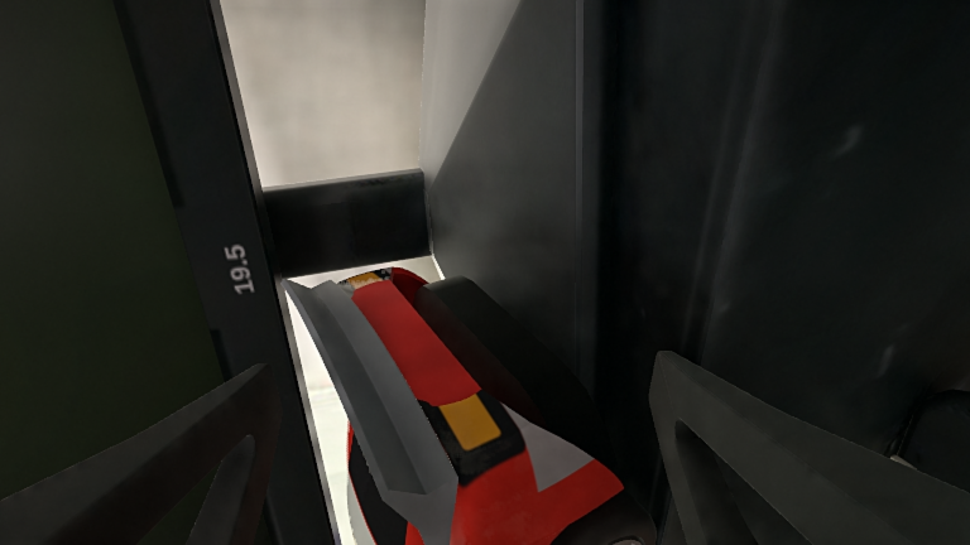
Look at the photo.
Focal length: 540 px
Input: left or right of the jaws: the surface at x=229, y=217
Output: left
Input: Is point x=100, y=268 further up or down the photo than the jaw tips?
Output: up
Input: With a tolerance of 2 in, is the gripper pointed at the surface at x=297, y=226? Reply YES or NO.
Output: NO
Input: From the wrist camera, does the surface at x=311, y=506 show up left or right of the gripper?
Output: left
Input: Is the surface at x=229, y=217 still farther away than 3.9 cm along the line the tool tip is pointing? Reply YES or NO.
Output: YES
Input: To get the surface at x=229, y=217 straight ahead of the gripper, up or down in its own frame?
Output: up
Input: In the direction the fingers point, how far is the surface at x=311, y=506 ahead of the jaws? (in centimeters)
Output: about 4.8 cm
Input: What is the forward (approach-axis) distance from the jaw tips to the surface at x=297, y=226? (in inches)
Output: about 4.4 in
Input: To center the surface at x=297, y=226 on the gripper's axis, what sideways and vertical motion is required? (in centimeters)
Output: 6.8 cm left; 1.4 cm down
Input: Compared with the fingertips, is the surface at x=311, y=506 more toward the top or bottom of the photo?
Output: bottom
